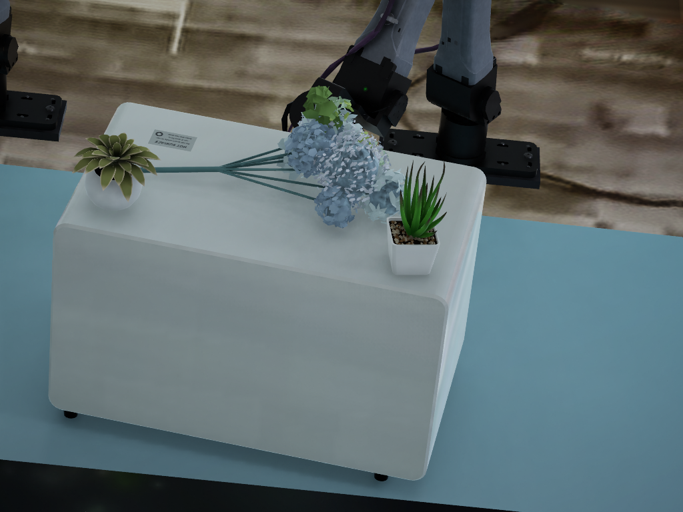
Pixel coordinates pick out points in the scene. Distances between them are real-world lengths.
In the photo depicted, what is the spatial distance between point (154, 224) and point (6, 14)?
2.072 feet

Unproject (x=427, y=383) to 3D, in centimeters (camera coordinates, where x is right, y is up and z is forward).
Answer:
(9.1, -13.5, 290.2)

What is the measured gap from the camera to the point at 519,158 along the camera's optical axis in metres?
3.52

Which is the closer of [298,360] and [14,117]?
[298,360]

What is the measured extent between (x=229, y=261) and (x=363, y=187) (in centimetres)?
16.3

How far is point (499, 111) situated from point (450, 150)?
8.1 centimetres

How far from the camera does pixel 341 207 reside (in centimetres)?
289.5

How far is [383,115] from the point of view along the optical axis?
3195 mm

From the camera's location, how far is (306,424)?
9.739ft

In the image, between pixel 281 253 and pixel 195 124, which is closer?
pixel 281 253

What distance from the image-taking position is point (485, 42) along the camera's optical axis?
3388mm

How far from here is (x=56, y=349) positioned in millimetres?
2981

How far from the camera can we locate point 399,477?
9.791 ft

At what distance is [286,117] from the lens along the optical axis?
318.0 centimetres

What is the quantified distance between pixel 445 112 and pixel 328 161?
0.61 meters

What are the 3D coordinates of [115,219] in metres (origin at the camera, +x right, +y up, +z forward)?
(-0.241, 0.039, 2.897)

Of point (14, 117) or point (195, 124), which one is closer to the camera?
point (195, 124)

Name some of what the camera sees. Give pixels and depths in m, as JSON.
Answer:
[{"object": "green succulent", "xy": [118, 170], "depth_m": 2.863}, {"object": "green aloe plant", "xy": [411, 255], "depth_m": 2.839}]
